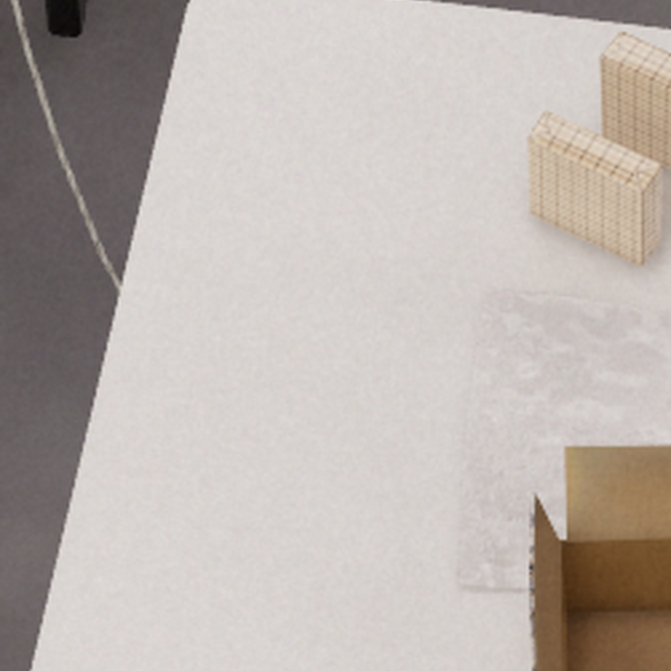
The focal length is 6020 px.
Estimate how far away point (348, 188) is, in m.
4.626
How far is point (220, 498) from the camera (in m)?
4.458
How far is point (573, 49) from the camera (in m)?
4.710
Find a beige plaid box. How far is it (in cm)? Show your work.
Location: (586, 204)
Edges: (526, 157), (660, 220)
Span in pixels = √((660 − 526)² + (220 − 157)²) = 148 px
Actual span ≈ 11.2 cm
Depth = focal length × actual span / span in pixels = 6020 × 11.2 / 148 = 455.6 cm
